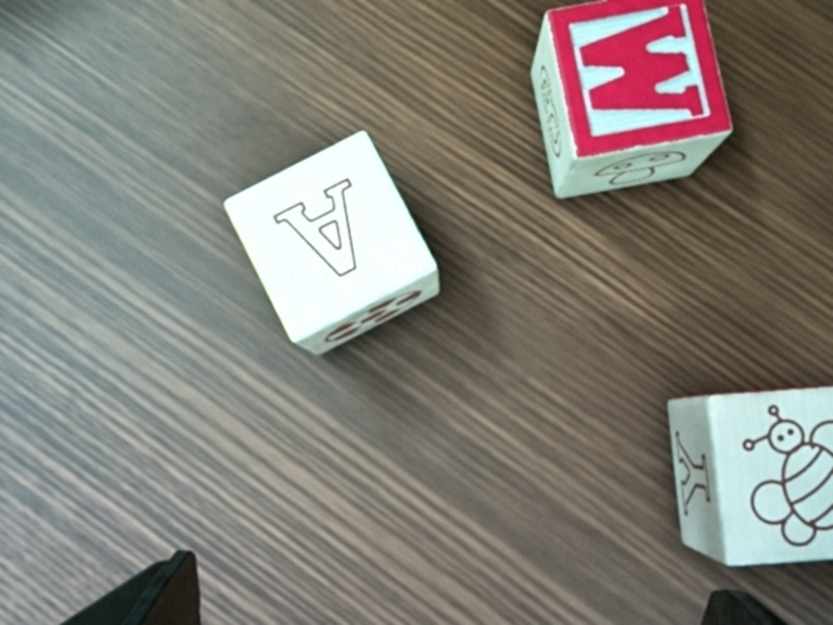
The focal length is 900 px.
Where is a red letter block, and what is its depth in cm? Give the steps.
Location: (620, 83)
Edge pixels: (538, 109), (720, 72)
Span in the image = sqrt((720 - 538)^2 + (109 - 72)^2) = 186 px
Actual span: about 3.8 cm
Depth = focal length * actual span / span in the image = 900 * 3.8 / 186 = 18.4 cm
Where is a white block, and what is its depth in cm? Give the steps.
Location: (322, 253)
Edge pixels: (262, 282), (407, 208)
Span in the image = sqrt((407 - 262)^2 + (282 - 208)^2) = 163 px
Actual span: about 3.0 cm
Depth = focal length * actual span / span in the image = 900 * 3.0 / 163 = 16.6 cm
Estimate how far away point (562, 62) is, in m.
0.169
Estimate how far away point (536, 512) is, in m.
0.188
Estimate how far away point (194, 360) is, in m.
0.195
